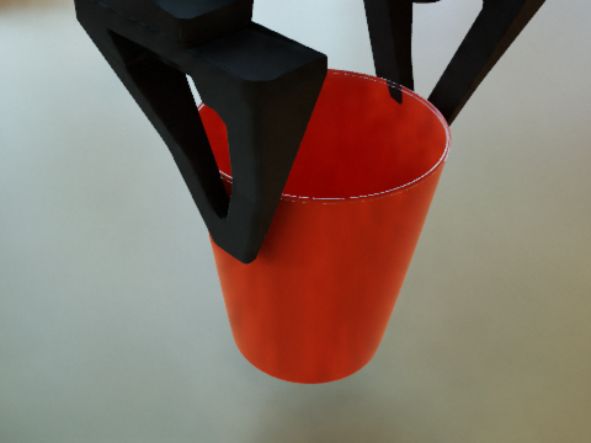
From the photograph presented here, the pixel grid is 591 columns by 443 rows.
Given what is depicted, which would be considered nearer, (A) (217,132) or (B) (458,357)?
(A) (217,132)

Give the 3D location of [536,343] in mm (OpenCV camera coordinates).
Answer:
(97, 49, 323)

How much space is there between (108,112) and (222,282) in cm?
24.6

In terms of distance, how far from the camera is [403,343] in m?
0.321

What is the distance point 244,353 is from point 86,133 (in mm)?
227

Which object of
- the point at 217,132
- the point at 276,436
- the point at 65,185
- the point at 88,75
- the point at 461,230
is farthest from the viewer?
the point at 88,75

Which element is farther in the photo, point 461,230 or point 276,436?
point 461,230

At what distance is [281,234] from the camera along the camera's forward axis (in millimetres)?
216

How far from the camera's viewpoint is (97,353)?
31.2cm

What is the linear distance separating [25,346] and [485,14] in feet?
0.706

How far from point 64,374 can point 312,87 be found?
0.189m

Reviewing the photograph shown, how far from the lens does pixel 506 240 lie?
37.6cm

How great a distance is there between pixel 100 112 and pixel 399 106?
0.257m

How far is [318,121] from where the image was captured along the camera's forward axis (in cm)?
27.7

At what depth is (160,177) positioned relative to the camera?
0.414 metres

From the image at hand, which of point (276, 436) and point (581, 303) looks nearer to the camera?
point (276, 436)

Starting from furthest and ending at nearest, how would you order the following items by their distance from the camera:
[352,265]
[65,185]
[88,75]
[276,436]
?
[88,75]
[65,185]
[276,436]
[352,265]

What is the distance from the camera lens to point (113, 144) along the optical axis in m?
0.439

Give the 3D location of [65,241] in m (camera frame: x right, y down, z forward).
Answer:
(-0.109, 0.010, 0.369)

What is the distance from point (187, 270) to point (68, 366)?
72 millimetres

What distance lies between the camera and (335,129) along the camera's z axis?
277 millimetres

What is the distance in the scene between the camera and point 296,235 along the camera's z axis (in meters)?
0.215

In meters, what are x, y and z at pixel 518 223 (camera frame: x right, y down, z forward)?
(0.108, 0.001, 0.387)
